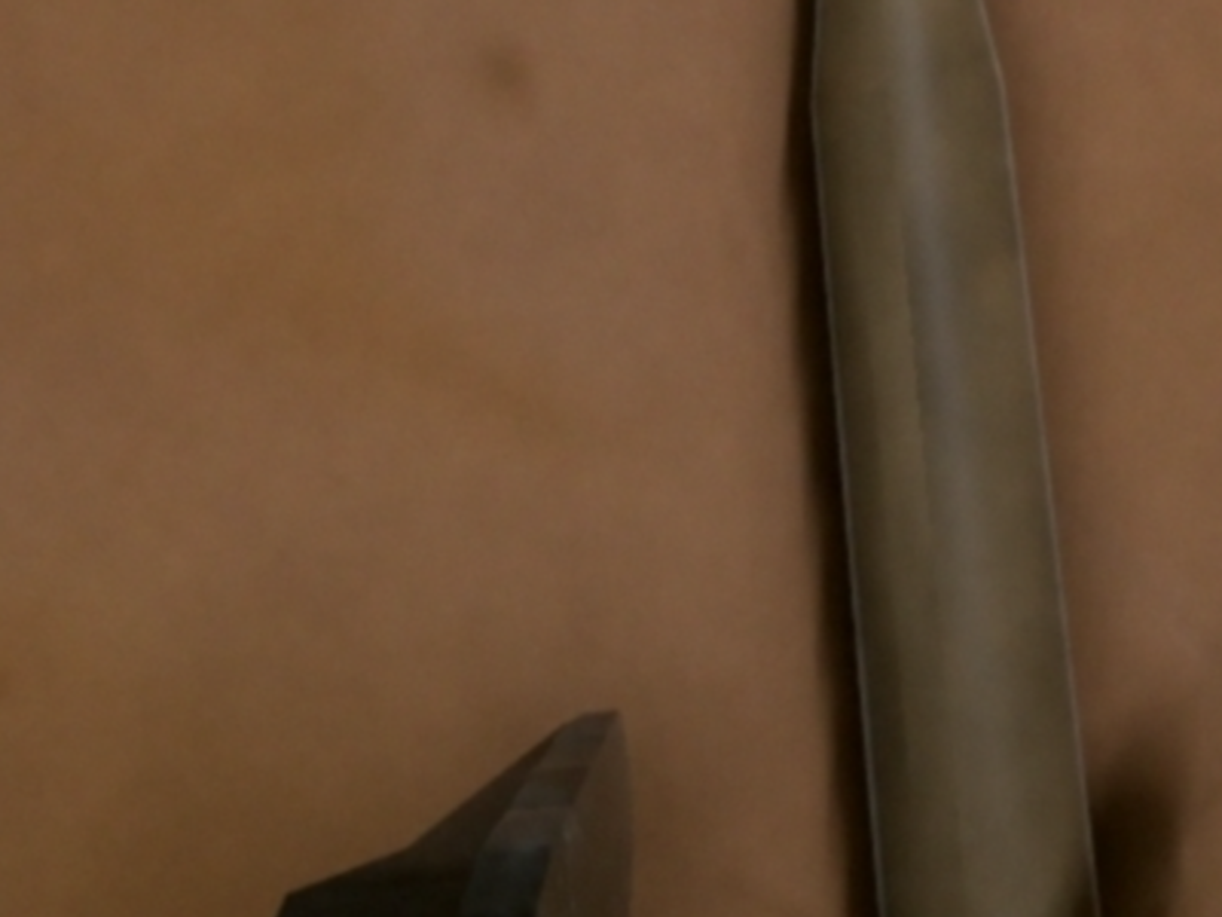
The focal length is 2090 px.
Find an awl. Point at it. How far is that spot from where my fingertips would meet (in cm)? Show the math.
Where the fingertips would meet: pixel (944, 725), depth ≈ 14.2 cm
Awl: pixel (951, 805), depth ≈ 14.5 cm
Ahead = object depth − fingertip depth = 14.5 − 14.2 = 0.3 cm
Right of the fingertips ≈ 0.1 cm
Down from the fingertips ≈ 0.6 cm
Distance = √(ahead² + right² + down²) = √(0.3² + 0.1² + 0.6²) = 0.7 cm
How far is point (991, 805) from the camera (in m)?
0.145
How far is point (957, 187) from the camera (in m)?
0.143
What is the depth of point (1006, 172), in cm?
14.6
